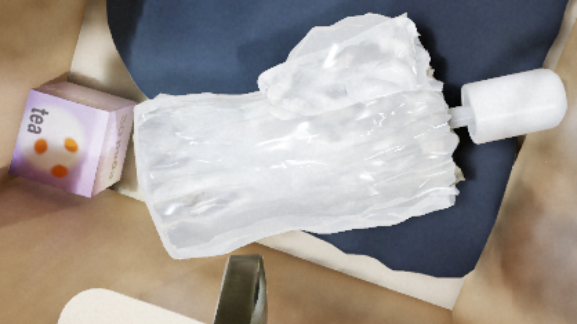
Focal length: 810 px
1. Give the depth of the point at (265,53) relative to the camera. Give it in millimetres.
502
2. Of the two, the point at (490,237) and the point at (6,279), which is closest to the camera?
point at (6,279)
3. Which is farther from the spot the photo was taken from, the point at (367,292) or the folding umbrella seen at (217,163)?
point at (367,292)
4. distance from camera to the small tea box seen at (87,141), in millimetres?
512
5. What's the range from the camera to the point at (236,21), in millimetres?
501
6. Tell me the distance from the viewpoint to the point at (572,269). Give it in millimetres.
345
